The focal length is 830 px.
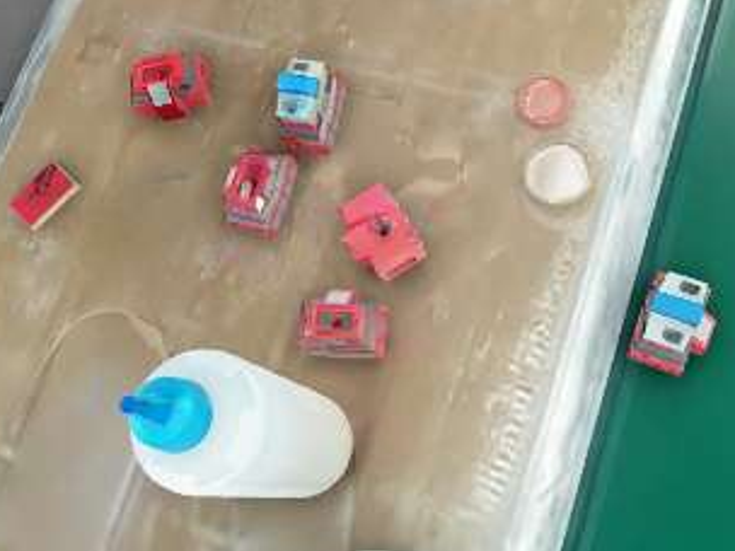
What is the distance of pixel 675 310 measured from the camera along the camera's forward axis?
1.348ft

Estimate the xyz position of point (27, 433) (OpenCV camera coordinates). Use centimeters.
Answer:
(-20.7, 9.7, 51.7)

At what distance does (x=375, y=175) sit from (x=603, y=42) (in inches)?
6.32

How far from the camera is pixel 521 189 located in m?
0.489

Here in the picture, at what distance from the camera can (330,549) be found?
460mm

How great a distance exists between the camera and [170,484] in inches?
12.85

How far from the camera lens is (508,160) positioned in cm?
49.5

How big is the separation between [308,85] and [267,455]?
23.4 cm

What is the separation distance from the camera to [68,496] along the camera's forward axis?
0.501 metres

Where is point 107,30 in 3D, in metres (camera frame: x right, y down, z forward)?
(-0.181, -0.171, 0.584)

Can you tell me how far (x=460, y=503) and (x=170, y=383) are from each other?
20.7cm

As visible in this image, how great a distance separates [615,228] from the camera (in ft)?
1.543

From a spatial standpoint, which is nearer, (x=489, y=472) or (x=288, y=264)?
(x=489, y=472)

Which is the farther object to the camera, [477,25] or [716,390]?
[477,25]

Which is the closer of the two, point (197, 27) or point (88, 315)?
point (88, 315)

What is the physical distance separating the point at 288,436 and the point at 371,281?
15.6 centimetres

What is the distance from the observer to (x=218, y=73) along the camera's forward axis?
1.821ft
